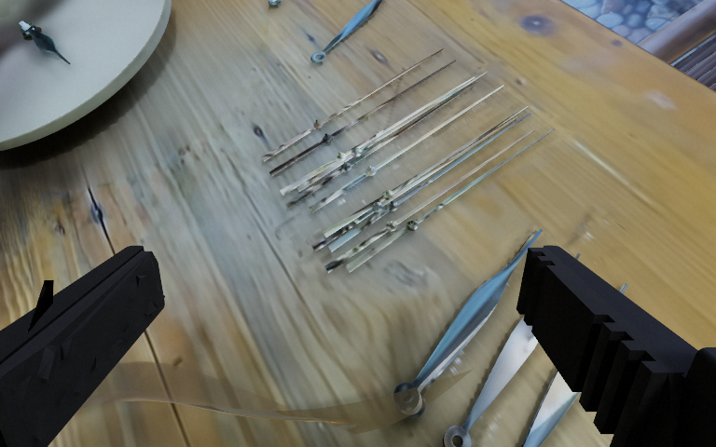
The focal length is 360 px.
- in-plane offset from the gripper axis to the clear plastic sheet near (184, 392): left 7.3 cm, down 8.6 cm
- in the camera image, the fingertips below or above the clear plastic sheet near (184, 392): above
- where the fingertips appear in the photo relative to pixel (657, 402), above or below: above
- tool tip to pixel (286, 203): 12.8 cm
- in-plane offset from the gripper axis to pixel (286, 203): left 3.6 cm, down 2.3 cm
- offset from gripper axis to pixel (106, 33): left 17.1 cm, up 7.0 cm
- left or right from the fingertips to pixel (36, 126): left
